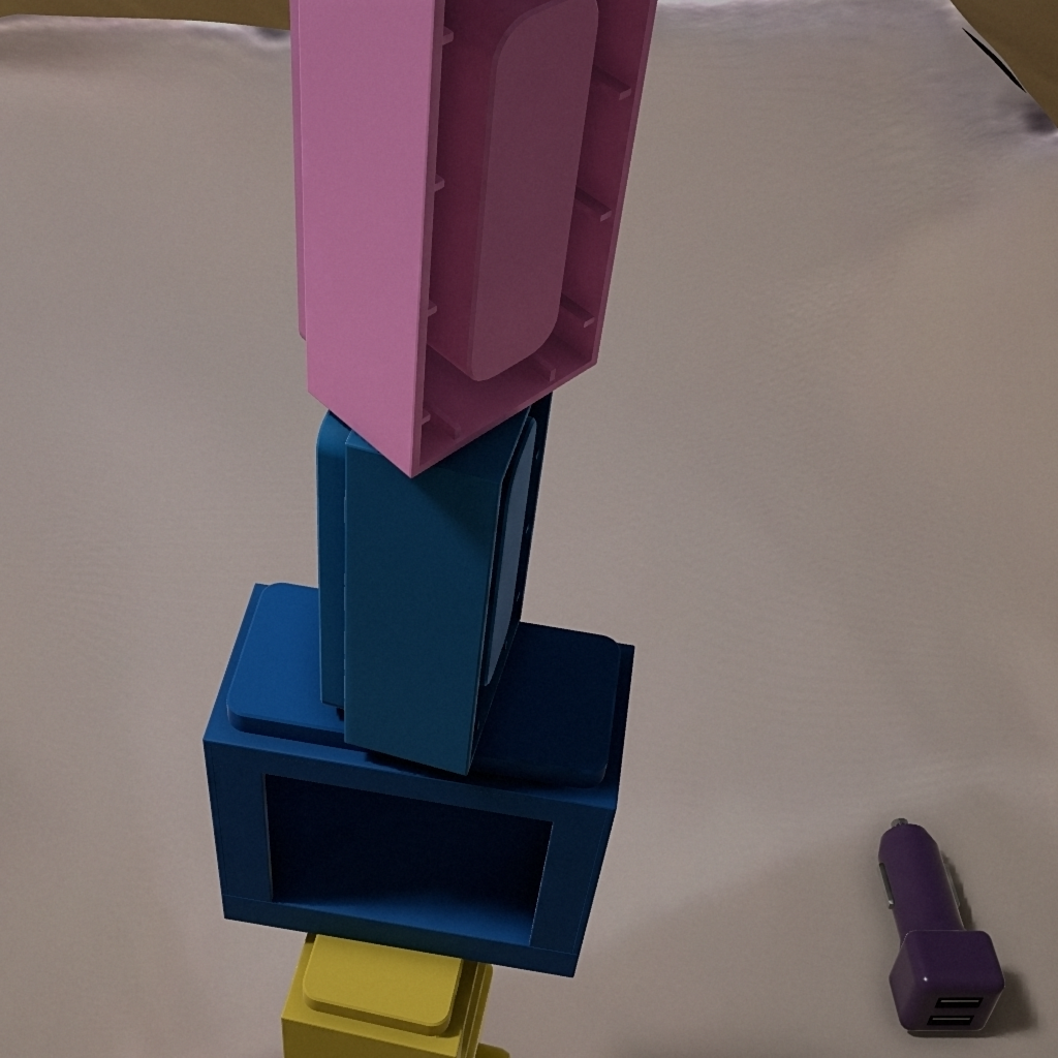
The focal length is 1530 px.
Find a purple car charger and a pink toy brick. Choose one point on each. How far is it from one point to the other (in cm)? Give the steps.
Purple car charger: at (920, 884), depth ≈ 45.8 cm
Pink toy brick: at (400, 269), depth ≈ 15.7 cm
Offset across the image ≈ 18.7 cm
Depth offset = 45.8 - 15.7 = 30.1 cm
Straight-line distance = √(offset across the image² + depth offset²) = √(18.7² + 30.1²) = 35.4 cm
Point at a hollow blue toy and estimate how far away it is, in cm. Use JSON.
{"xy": [300, 803], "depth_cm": 28.1}
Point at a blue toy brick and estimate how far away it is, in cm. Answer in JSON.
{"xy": [453, 566], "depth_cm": 19.2}
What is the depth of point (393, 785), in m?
0.234
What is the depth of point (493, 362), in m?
0.176
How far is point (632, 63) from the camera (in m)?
0.162
